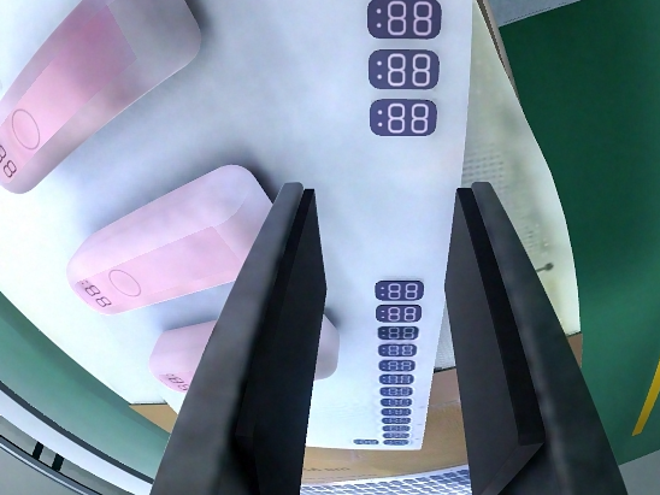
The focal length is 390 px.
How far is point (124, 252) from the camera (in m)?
0.103
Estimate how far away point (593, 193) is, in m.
1.008
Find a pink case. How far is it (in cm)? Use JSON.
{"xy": [118, 49], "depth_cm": 6.8}
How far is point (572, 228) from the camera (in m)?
1.083
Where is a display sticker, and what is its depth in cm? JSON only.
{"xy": [404, 124], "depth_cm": 10.4}
